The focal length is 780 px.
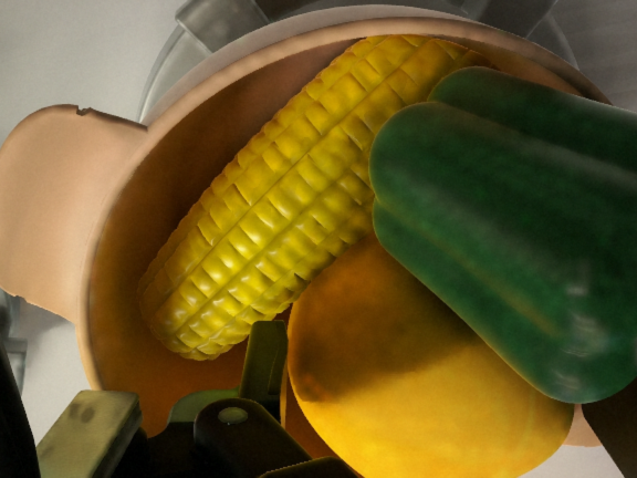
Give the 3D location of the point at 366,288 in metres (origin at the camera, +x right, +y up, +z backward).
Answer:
(0.010, -0.010, -0.158)

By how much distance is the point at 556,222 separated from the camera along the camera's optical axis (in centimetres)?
11.3

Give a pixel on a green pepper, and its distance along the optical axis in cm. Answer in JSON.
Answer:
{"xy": [492, 188], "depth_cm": 12.1}

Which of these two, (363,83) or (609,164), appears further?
(363,83)

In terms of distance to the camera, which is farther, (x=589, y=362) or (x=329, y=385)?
(x=329, y=385)

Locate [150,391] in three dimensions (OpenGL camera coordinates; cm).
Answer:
(-3.8, -3.4, -17.5)

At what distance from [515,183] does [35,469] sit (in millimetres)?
82

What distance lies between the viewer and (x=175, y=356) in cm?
19.0

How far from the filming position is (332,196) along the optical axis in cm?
15.6

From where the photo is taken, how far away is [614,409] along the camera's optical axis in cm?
15.3

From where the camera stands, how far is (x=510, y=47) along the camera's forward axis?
13.4 centimetres

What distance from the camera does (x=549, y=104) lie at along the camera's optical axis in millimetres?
133

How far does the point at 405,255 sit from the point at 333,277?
0.024 m

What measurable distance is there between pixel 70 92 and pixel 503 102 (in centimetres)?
12.1

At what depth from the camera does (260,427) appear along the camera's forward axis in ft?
0.382

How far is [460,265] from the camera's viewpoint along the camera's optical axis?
134 mm

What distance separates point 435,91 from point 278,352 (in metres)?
0.057

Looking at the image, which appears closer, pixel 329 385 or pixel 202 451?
pixel 202 451
